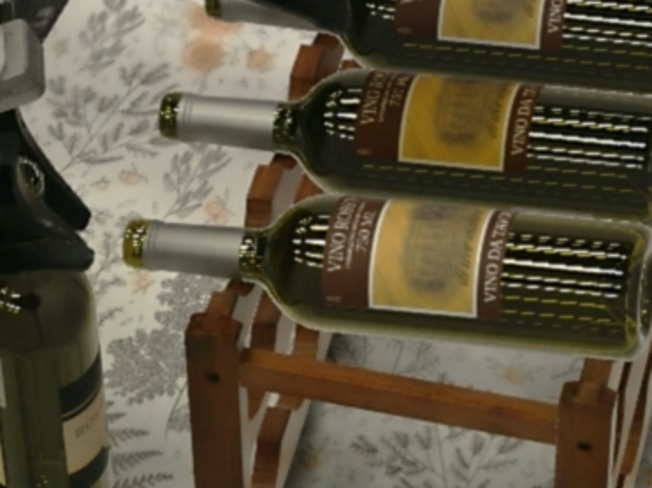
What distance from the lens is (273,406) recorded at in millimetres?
2277

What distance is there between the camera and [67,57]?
2.477 meters

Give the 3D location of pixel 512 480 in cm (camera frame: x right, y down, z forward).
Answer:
(11.4, 14.5, 223.6)

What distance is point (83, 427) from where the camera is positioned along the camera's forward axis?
84.11 inches

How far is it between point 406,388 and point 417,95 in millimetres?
174

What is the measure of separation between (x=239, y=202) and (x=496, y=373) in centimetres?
21.8

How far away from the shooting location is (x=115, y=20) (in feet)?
8.199

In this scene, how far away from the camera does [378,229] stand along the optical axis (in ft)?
6.459

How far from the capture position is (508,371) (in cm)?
229.3

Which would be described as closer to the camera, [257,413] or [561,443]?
[561,443]

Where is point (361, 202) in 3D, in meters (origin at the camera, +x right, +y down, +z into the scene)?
(0.019, -0.022, 1.987)

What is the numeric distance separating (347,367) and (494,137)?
15.4 centimetres

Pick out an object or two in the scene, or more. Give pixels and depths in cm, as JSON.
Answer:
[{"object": "green wine bottle", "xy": [16, 336], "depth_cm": 206.2}]

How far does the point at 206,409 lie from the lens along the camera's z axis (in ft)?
6.607

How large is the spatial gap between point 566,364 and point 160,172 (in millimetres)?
308

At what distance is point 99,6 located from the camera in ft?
8.229
